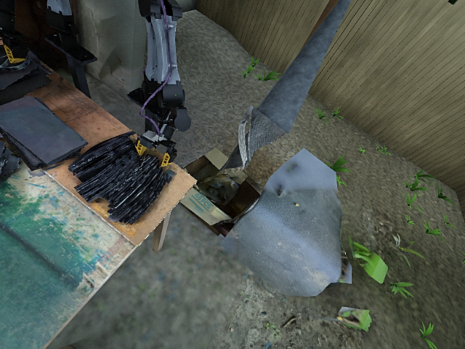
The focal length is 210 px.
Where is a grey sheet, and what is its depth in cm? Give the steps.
Pixel: (275, 241)
Edges: (260, 196), (351, 266)
Apparent size = √((351 - 260)² + (266 - 196)²) = 115 px
Physical size ≈ 72.7 cm
Distance from the camera = focal length × physical size / apparent size = 210 × 72.7 / 115 = 132.8 cm
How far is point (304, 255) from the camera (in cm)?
126.1
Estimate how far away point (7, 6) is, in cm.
62.9
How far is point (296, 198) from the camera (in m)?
1.33
